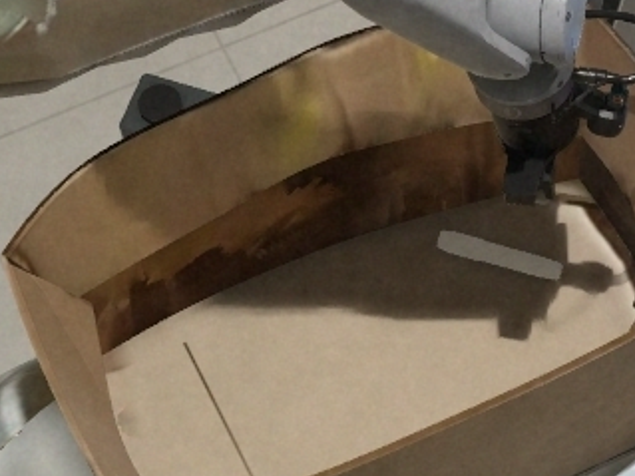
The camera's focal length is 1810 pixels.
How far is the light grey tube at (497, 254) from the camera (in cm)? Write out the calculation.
Physical size ≈ 11.9 cm
Edges: (438, 238), (561, 273)
Apparent size = sqrt((561 - 438)^2 + (273 - 238)^2) = 128 px
Distance = focal length * physical size / apparent size = 1810 * 11.9 / 128 = 168.3 cm
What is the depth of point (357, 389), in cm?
162.3
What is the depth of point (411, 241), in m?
1.695
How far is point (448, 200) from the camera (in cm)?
170.1
